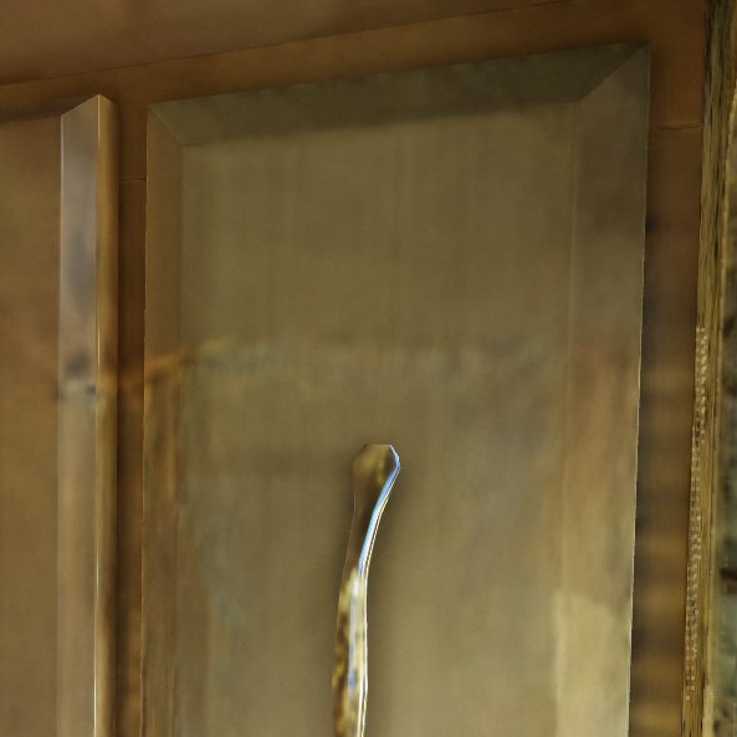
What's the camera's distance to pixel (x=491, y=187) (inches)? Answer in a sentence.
Pixel (x=491, y=187) lies at roughly 8.9 in from the camera.
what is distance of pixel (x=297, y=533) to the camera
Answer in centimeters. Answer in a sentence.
From the lens, pixel (x=297, y=533) is about 23.7 cm away.
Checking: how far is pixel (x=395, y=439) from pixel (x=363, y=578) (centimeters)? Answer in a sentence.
The vector from pixel (x=395, y=439) to pixel (x=363, y=578) has a length of 4.2 cm.
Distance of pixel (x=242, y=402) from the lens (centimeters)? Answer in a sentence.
Pixel (x=242, y=402) appears at a camera distance of 24.5 cm.
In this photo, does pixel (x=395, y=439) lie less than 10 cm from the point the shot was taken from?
No
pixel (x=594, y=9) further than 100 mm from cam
Yes
